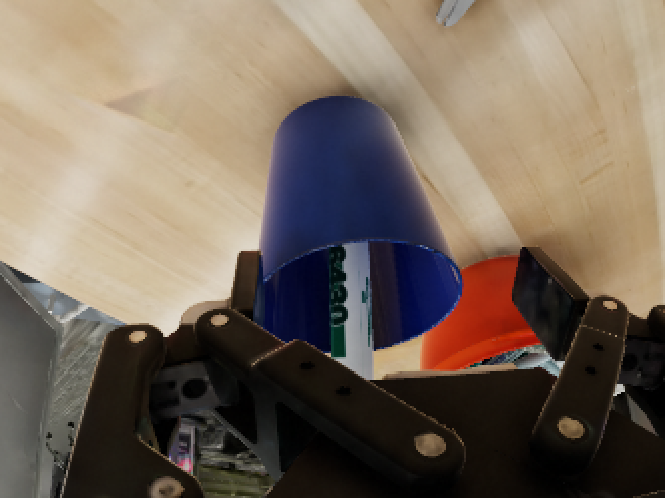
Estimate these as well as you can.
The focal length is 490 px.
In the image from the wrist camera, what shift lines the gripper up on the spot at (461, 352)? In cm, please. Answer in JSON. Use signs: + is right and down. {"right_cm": 6.7, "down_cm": 10.3}
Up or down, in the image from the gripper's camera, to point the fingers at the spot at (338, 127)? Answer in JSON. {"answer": "up"}
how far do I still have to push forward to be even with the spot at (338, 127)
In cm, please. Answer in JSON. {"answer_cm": 5.0}
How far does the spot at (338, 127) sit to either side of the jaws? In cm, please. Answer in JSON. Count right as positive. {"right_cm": -1.3}
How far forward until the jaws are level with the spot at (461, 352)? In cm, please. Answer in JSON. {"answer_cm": 7.4}
